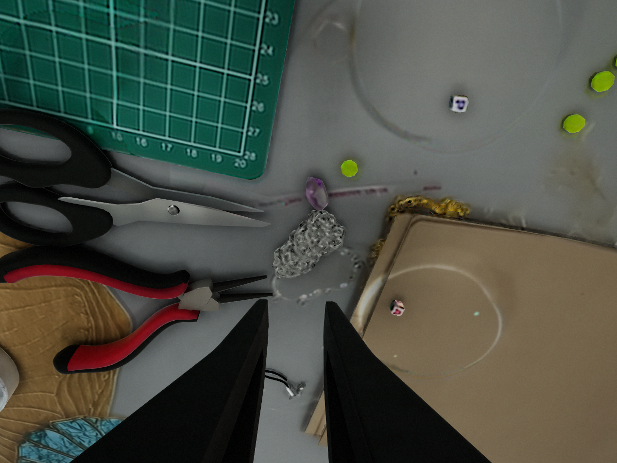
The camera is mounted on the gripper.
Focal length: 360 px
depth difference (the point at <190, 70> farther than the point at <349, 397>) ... 6.5 cm.
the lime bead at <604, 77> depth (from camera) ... 13.1 cm.
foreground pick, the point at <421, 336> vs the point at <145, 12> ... The point at <145, 12>.
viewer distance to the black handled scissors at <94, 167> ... 14.3 cm.
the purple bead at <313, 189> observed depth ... 15.2 cm.
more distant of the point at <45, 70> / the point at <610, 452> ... The point at <610, 452>.
